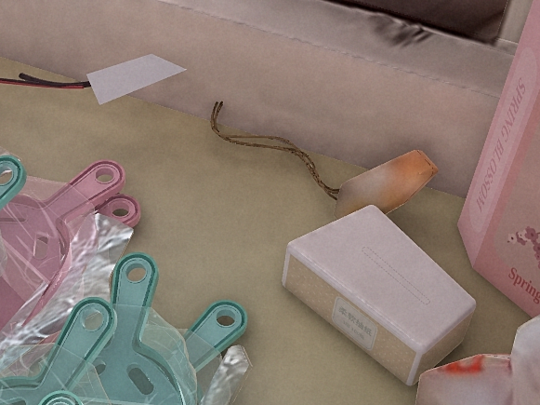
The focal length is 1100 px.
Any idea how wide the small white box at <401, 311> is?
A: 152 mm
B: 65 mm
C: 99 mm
C
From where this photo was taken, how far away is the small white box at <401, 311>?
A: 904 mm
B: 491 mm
A
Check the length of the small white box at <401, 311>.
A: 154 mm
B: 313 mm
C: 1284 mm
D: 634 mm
A
